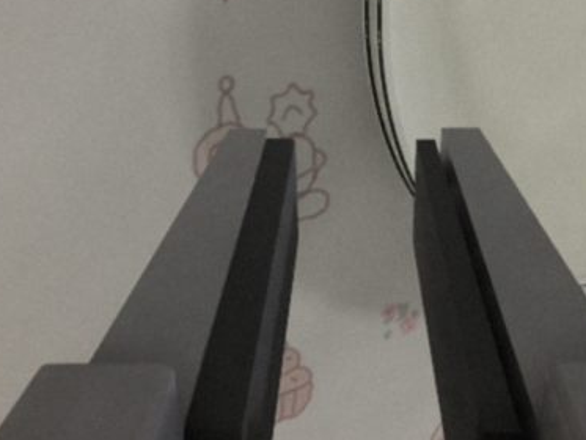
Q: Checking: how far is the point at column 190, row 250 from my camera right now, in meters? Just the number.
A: 0.058
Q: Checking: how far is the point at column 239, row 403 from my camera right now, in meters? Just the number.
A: 0.043
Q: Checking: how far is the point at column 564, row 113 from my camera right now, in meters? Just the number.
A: 0.254
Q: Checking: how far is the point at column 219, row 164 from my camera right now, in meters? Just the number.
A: 0.073
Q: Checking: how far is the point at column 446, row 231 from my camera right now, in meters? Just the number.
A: 0.061
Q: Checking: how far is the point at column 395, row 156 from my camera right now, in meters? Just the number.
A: 0.203
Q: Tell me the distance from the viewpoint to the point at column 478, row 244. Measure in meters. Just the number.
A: 0.058
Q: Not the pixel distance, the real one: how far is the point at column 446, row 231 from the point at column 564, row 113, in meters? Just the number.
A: 0.212
